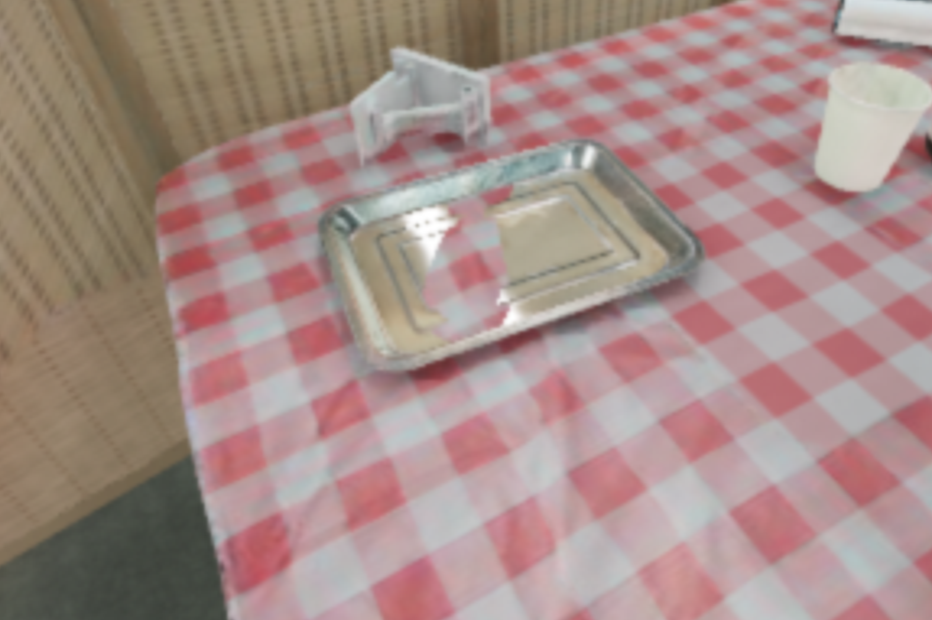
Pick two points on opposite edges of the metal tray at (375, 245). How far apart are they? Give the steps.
Actual size: about 25.0 cm
Edge pixels: (341, 296), (652, 193)
Size in pixels = sqrt((652 - 341)^2 + (296 - 193)^2) = 328 px
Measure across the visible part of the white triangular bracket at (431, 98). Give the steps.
Actual size: about 12.0 cm
Edge pixels: (351, 113), (490, 87)
Size in pixels = sqrt((490 - 351)^2 + (113 - 87)^2) = 141 px
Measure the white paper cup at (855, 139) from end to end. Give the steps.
Actual size: about 10.2 cm
Edge pixels: (833, 184), (892, 68)
Size in pixels = sqrt((892 - 833)^2 + (184 - 68)^2) = 130 px
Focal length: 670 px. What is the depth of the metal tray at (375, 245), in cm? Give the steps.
Distance from the camera = focal length * actual size / size in pixels = 670 * 25.0 / 328 = 51.1 cm
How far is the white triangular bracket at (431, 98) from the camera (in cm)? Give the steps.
Distance from the camera = focal length * actual size / size in pixels = 670 * 12.0 / 141 = 57.0 cm
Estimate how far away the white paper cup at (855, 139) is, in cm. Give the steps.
Distance from the camera = focal length * actual size / size in pixels = 670 * 10.2 / 130 = 52.6 cm
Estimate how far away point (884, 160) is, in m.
0.527
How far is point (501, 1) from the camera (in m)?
0.986
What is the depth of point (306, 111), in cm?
95.4
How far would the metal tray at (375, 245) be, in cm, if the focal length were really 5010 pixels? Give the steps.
Distance from the camera = focal length * actual size / size in pixels = 5010 * 25.0 / 328 = 381.9 cm
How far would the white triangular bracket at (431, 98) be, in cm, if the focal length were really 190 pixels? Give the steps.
Distance from the camera = focal length * actual size / size in pixels = 190 * 12.0 / 141 = 16.2 cm
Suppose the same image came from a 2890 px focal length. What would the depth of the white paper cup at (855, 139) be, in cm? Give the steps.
Distance from the camera = focal length * actual size / size in pixels = 2890 * 10.2 / 130 = 226.8 cm
